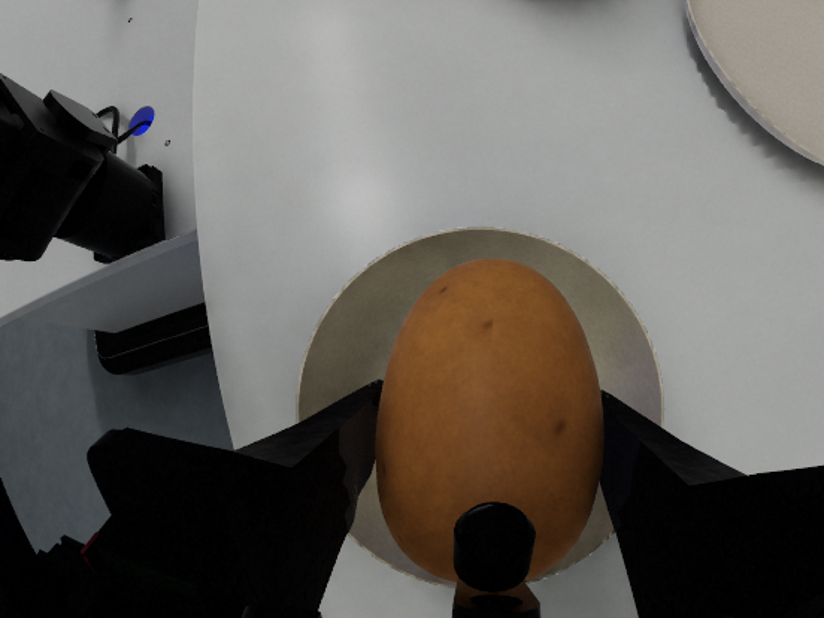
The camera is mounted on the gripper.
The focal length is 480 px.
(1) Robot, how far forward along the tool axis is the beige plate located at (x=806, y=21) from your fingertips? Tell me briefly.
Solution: The beige plate located at (x=806, y=21) is 21.8 centimetres ahead.
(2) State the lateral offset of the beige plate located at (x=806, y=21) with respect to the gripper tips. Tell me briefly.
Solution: 25.3 centimetres right.
